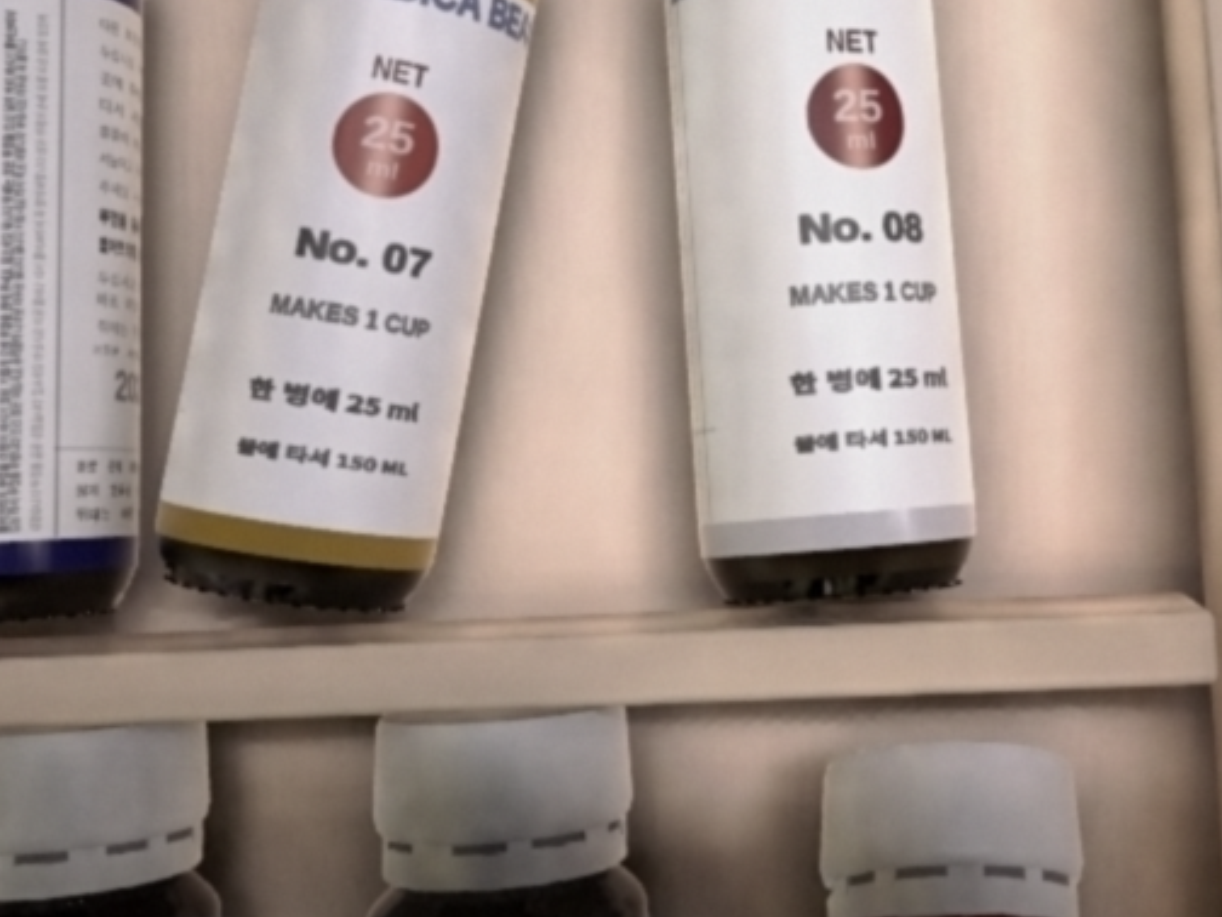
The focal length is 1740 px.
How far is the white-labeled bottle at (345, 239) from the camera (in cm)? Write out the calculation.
True span ≈ 2.3 cm
Endpoints: (218, 214), (486, 268)
Apparent span = √((486 − 218)² + (268 − 214)²) = 273 px
Distance from the camera = focal length × true span / apparent span = 1740 × 2.3 / 273 = 14.7 cm
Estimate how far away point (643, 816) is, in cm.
16.2
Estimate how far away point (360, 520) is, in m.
0.15
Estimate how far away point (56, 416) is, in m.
0.15
